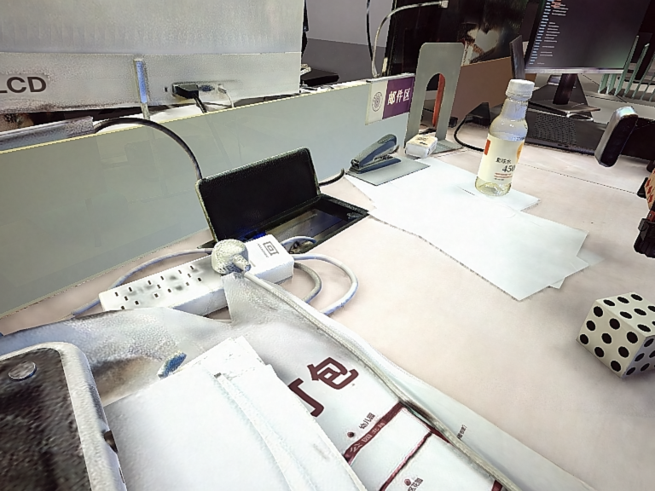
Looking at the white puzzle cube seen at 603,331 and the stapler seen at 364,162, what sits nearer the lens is the white puzzle cube.
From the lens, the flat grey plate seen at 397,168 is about 89.0 cm away.
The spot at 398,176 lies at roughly 85.2 cm from the camera.
